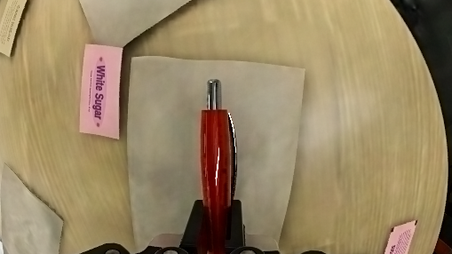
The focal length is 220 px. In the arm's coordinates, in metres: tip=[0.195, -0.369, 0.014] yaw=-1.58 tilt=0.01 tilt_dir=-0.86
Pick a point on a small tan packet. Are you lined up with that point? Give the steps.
Small tan packet: pixel (8, 31)
Where the gripper would land: (222, 193)
Gap right in the picture ≈ -0.206 m
Gap up in the picture ≈ 0.128 m
Picture right, in the arm's axes = (cos(yaw), sin(yaw)) = (cos(-1.58), sin(-1.58)) = (-0.009, -1.000)
Picture up, in the arm's axes = (-sin(yaw), cos(yaw)) = (1.000, -0.009)
Move = gap right · picture right + gap up · picture up = -0.206 · (-0.009, -1.000) + 0.128 · (1.000, -0.009) = (0.130, 0.205) m
Target = tip + move = (0.195, -0.369) + (0.130, 0.205) = (0.325, -0.164) m
Distance to move = √(0.130² + 0.205²) = 0.243 m
Lined up (within 0.02 m)? 0.243 ≥ 0.02, so no
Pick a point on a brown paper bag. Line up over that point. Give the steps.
Brown paper bag: pixel (24, 247)
Where the gripper would land: (222, 193)
Gap right in the picture ≈ -0.240 m
Gap up in the picture ≈ -0.108 m
Picture right, in the arm's axes = (cos(yaw), sin(yaw)) = (cos(-1.58), sin(-1.58)) = (-0.009, -1.000)
Picture up, in the arm's axes = (-sin(yaw), cos(yaw)) = (1.000, -0.009)
Move = gap right · picture right + gap up · picture up = -0.240 · (-0.009, -1.000) + (-0.108) · (1.000, -0.009) = (-0.106, 0.241) m
Target = tip + move = (0.195, -0.369) + (-0.106, 0.241) = (0.089, -0.128) m
Distance to move = √((-0.106)² + 0.241²) = 0.263 m
Lined up before the move (within 0.02 m)? 0.263 ≥ 0.02, so no
